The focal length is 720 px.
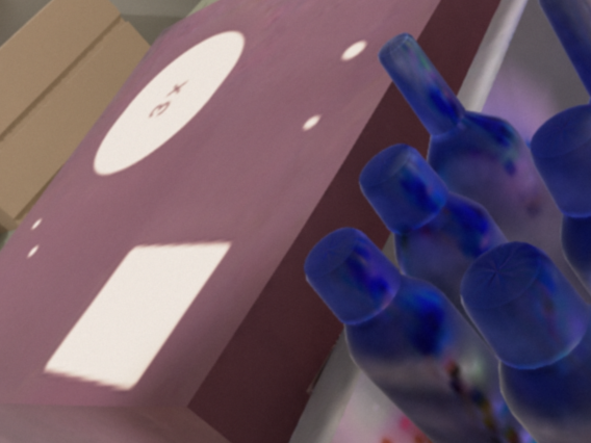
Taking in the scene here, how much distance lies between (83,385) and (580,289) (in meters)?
0.16

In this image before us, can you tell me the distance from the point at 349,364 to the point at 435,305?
1.46 inches

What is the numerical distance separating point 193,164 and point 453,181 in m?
0.17

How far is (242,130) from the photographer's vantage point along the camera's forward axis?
0.31 m

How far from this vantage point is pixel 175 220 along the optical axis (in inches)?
11.33

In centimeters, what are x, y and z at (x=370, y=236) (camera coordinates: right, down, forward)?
(2.6, 0.5, 24.4)

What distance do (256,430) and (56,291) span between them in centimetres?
14.6

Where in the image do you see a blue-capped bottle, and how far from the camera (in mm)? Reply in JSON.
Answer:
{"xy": [439, 395], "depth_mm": 148}

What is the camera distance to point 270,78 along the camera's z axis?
334 mm

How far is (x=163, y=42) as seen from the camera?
49.7cm

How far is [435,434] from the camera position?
0.516 feet

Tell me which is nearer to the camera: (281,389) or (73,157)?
(281,389)

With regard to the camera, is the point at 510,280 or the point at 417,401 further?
the point at 417,401

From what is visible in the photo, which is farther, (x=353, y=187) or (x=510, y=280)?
(x=353, y=187)

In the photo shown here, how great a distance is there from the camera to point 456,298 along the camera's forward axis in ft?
0.53

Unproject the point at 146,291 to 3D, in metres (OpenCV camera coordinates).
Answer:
(-0.054, 0.025, 0.259)

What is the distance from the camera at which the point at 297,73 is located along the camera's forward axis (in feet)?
1.05

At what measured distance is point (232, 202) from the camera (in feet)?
0.88
